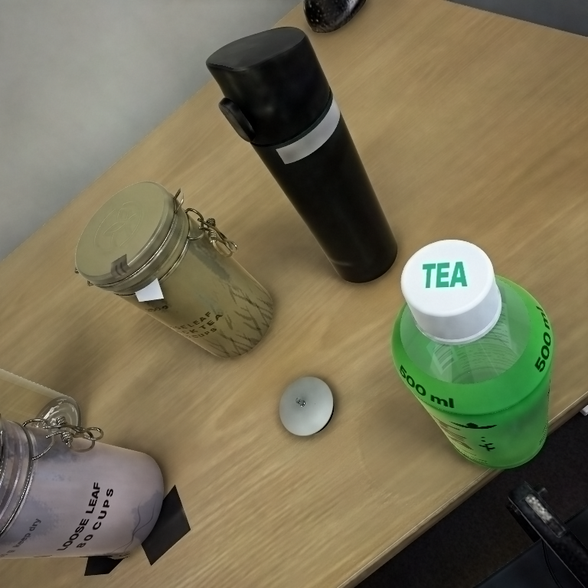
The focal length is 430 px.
Give me the range from the camera to the black tape at column 167, row 525. Give it in cm. 38.0 cm.
distance from camera to the olive green canister at column 112, row 246 in cm? 31.9 cm.
Say the depth of the black thermos bottle at column 325, row 192. Give it in cm. 31.0 cm.
What is the distance between the camera and the pale canister at column 101, row 511 in cm? 33.3 cm.
The surface at column 249, row 331: more than 20 cm from the lens or not? Answer yes or no. Yes.
